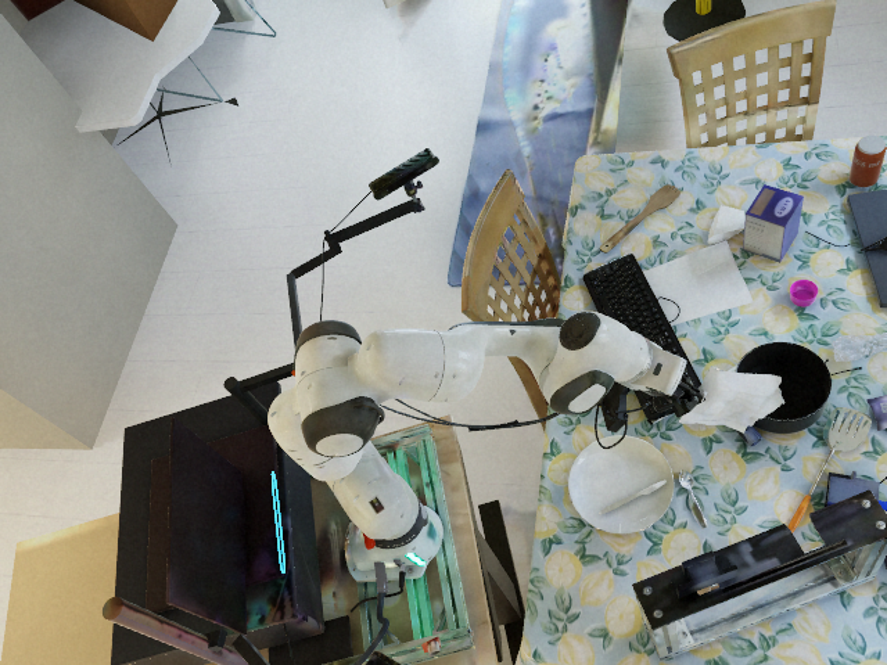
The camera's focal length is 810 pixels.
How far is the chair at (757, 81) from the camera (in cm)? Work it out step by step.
Physical span ≈ 37.8 cm
Edges: (680, 97), (823, 68)
Span in the image = √((823 - 680)² + (97 - 68)²) = 146 px
Depth = focal length · physical span / span in the image = 810 · 37.8 / 146 = 209.7 cm
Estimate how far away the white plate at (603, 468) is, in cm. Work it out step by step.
Physical span ≈ 21.7 cm
Edges: (568, 484), (673, 484)
Span in the image = 673 - 568 = 105 px
Depth = focal length · physical span / span in the image = 810 · 21.7 / 105 = 167.4 cm
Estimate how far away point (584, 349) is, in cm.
124.9
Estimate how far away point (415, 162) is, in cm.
186.3
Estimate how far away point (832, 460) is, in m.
1.641
